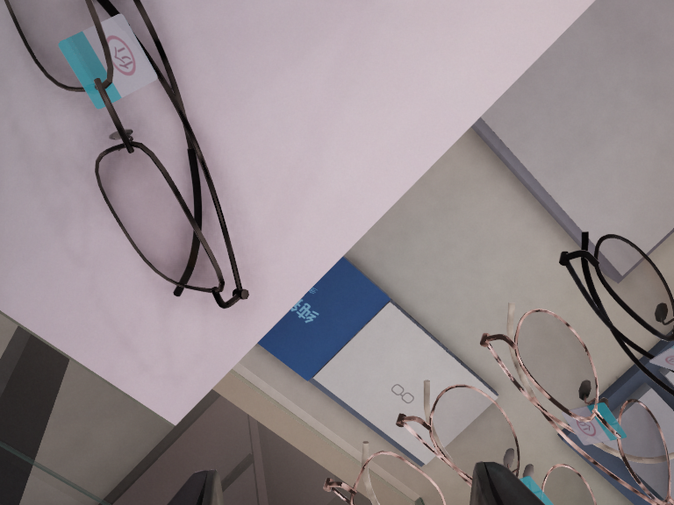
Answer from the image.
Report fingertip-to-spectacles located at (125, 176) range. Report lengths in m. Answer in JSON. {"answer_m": 0.130}
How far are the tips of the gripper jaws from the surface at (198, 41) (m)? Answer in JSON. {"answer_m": 0.149}
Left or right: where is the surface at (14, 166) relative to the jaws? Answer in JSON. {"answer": "left"}
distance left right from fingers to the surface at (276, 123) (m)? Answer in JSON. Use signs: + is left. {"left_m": 0.015}
